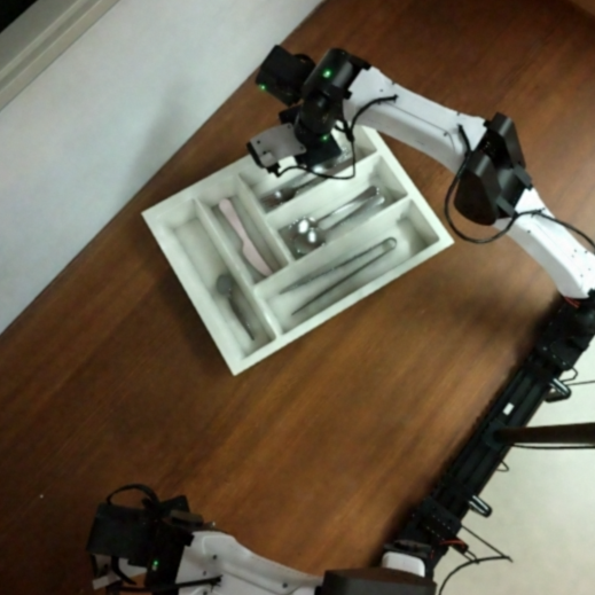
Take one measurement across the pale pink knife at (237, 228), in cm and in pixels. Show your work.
Physical span ≈ 16.4 cm
Endpoints: (221, 200), (265, 275)
Apparent span = √((265 - 221)² + (275 - 200)²) = 87 px
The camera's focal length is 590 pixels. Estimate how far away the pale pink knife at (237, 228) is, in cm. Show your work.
Depth = focal length × physical span / apparent span = 590 × 16.4 / 87 = 111.2 cm
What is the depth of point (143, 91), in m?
0.931
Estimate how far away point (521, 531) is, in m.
1.649
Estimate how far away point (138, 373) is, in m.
1.008
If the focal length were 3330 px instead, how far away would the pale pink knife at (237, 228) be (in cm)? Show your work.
Depth = focal length × physical span / apparent span = 3330 × 16.4 / 87 = 627.7 cm
